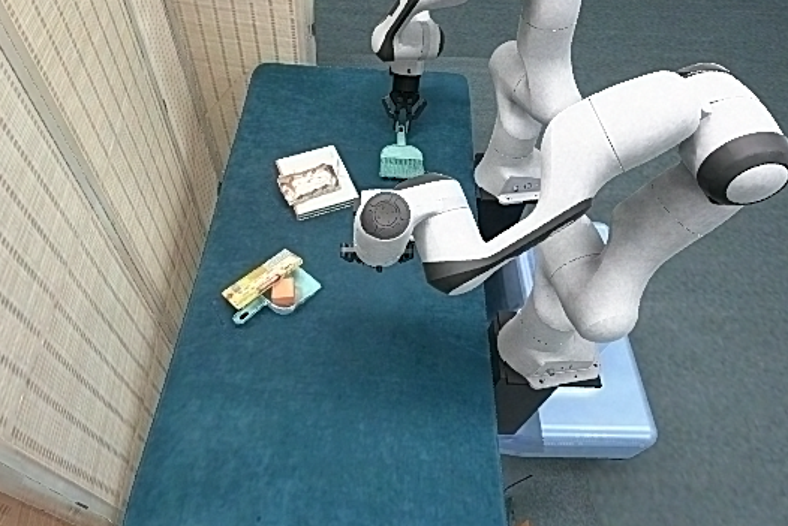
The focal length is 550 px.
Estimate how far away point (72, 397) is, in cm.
89.6
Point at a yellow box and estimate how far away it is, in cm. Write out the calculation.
Location: (274, 273)
Edges: (229, 301), (296, 254)
Size in pixels = √((296 - 229)² + (301 - 254)²) = 82 px
Actual size ≈ 18.4 cm
Depth = focal length · actual size / size in pixels = 550 · 18.4 / 82 = 123.4 cm
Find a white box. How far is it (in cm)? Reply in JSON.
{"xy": [324, 201], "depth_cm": 143.5}
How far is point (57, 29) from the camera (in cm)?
88.1
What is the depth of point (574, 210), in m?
0.72
